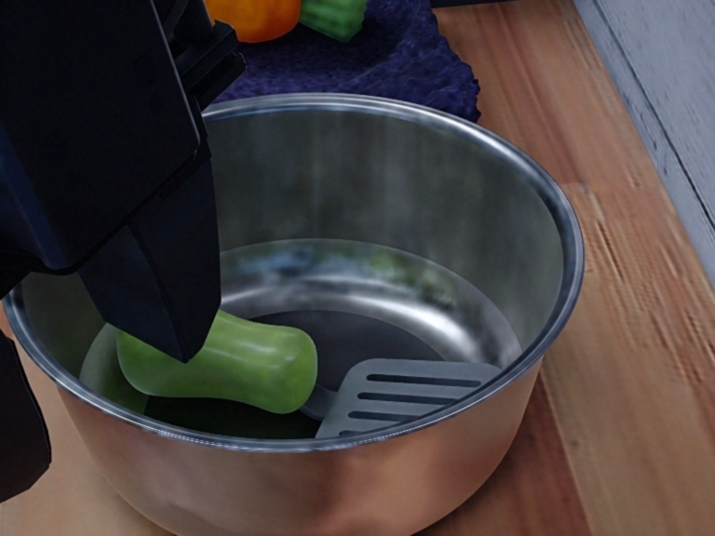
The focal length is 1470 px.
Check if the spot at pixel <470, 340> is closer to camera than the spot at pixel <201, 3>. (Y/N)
N.
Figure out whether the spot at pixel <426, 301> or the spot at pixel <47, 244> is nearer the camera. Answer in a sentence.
Pretty sure it's the spot at pixel <47, 244>.
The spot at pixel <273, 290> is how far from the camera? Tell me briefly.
About 35.5 cm.
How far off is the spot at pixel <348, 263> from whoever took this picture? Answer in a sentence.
I'd say 35.5 cm.
